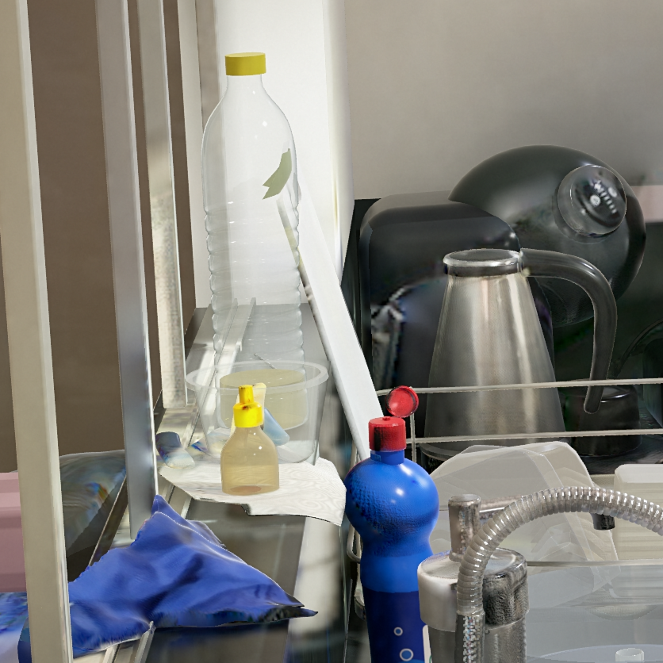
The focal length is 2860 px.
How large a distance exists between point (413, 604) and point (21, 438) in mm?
699

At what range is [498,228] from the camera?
297.1 cm

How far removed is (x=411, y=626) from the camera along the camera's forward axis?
2126mm

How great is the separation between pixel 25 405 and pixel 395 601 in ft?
2.30

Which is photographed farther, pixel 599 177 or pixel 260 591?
pixel 599 177

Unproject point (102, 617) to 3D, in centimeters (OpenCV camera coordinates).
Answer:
(-13.1, 16.3, 163.2)

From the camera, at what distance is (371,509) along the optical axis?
210.5 cm

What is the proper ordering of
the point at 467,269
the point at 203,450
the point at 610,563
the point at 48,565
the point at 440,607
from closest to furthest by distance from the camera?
the point at 48,565, the point at 440,607, the point at 203,450, the point at 610,563, the point at 467,269

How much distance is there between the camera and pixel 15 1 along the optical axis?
1.43m

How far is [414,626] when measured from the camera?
2126 mm

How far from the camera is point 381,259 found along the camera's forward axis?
9.771ft

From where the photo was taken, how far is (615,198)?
2.97 metres

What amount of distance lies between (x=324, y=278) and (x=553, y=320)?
0.58 metres

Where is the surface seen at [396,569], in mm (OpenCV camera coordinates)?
(48, 177, 2120)

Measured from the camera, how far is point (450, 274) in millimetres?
2812

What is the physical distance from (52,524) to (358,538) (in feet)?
3.42

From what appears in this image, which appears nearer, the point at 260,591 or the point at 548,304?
the point at 260,591
